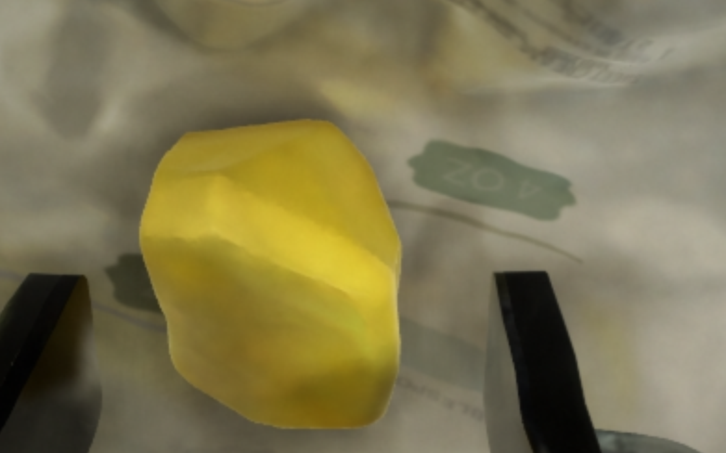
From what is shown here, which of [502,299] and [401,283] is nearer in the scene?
[502,299]

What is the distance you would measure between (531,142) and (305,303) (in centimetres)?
4.4

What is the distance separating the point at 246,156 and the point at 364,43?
0.02 metres

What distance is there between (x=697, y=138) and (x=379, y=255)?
4.6cm

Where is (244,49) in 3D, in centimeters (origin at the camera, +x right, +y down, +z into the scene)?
(-1.6, -2.3, 14.8)

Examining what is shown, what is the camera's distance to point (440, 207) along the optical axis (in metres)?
0.16

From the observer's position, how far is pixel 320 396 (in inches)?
5.59

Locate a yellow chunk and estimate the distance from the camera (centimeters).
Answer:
[259, 247], 12.5 centimeters

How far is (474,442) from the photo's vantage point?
0.18 m

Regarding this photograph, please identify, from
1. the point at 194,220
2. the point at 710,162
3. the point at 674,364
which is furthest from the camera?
the point at 674,364

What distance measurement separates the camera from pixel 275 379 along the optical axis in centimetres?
14.0

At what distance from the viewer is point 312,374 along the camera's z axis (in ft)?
0.46

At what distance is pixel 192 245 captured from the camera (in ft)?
0.41

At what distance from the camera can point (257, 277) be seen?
127mm

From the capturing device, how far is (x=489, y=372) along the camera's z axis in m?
0.14

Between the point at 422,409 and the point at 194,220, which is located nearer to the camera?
the point at 194,220

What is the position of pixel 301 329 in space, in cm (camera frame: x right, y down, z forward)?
(-0.7, 1.2, 13.3)

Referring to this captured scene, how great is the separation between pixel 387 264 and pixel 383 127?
25mm
